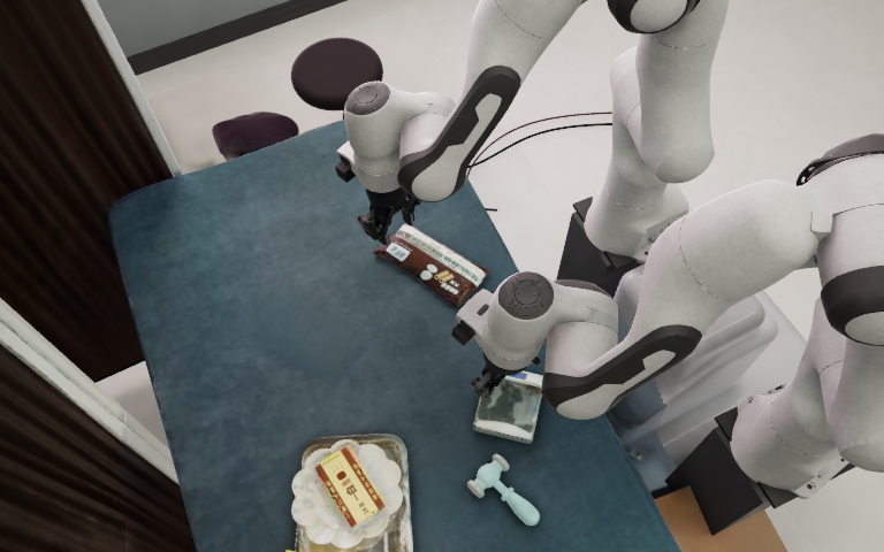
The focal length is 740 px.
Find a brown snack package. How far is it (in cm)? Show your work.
Pixel: (444, 275)
Endpoints: (392, 236), (474, 290)
Apparent size = √((474 - 392)² + (290 - 236)²) = 98 px
Physical size ≈ 20.1 cm
Distance from the camera = focal length · physical size / apparent size = 740 · 20.1 / 98 = 151.8 cm
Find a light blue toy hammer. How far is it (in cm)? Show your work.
Pixel: (490, 478)
Endpoints: (480, 468), (536, 523)
Apparent size = √((536 - 480)² + (523 - 468)²) = 78 px
Physical size ≈ 12.3 cm
Distance from the camera = focal length · physical size / apparent size = 740 · 12.3 / 78 = 116.7 cm
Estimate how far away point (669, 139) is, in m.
1.12
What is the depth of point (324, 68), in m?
2.07
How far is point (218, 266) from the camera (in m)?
1.46
